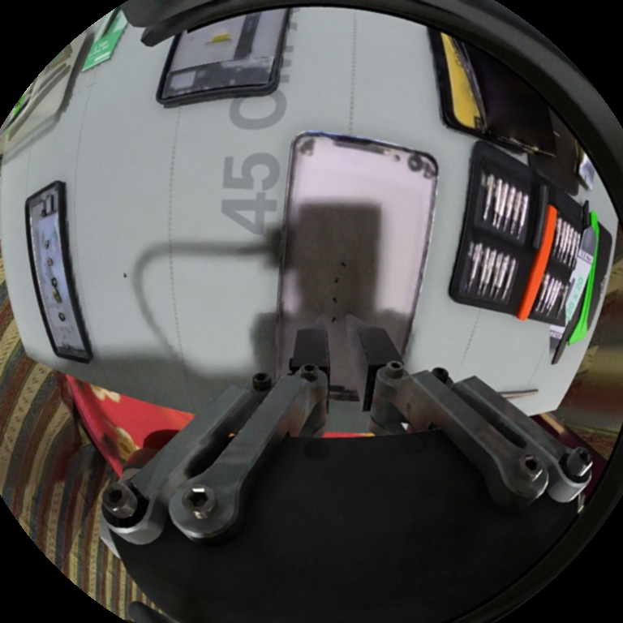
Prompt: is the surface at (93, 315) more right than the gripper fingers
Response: No

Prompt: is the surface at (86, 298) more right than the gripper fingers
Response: No

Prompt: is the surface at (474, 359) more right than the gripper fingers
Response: Yes

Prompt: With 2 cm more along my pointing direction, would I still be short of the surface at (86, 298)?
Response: No

